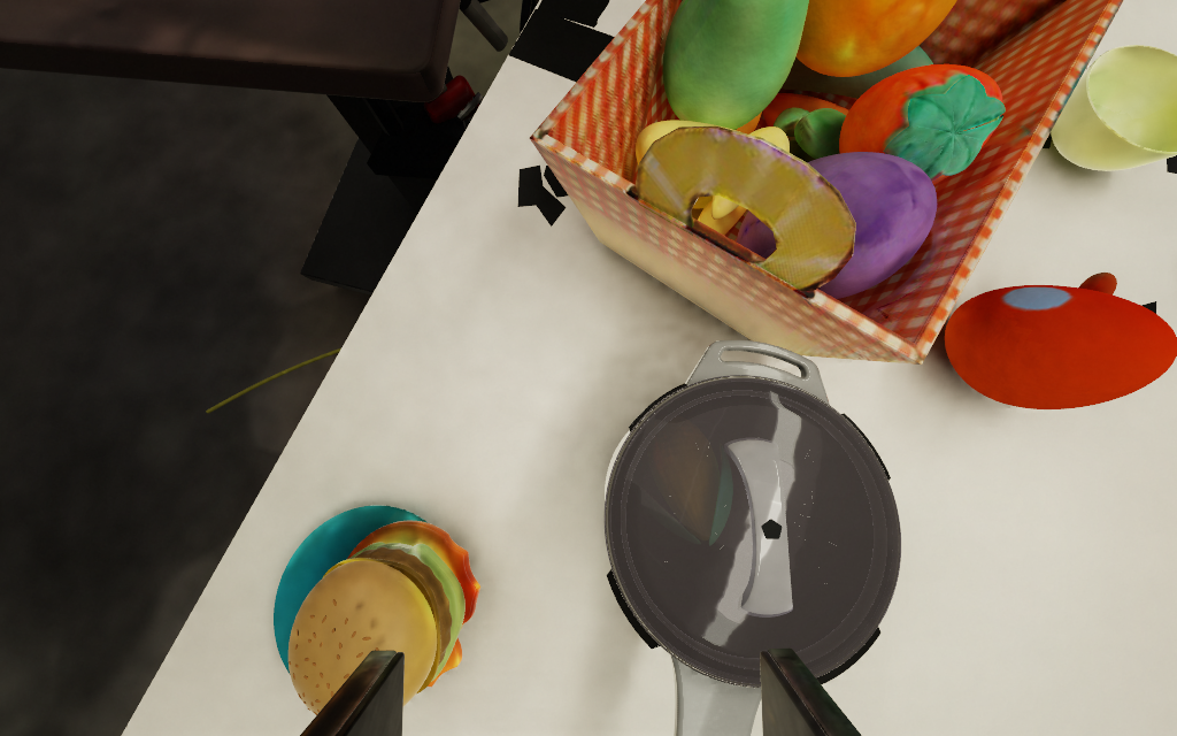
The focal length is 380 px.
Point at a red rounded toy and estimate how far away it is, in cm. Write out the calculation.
Location: (1023, 340)
Edge pixels: (1052, 285), (1071, 408)
Size in the image = √((1071 - 1052)² + (408 - 285)²) = 124 px
Real size ≈ 6.3 cm
Depth = focal length · real size / size in the image = 380 · 6.3 / 124 = 19.3 cm
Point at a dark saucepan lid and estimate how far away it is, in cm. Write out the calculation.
Location: (691, 496)
Edge pixels: (608, 555), (896, 504)
Size in the image = √((896 - 608)² + (555 - 504)²) = 292 px
Real size ≈ 10.8 cm
Depth = focal length · real size / size in the image = 380 · 10.8 / 292 = 14.1 cm
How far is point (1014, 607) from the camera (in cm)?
21.8
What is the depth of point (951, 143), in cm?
15.6
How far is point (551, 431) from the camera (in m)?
0.24
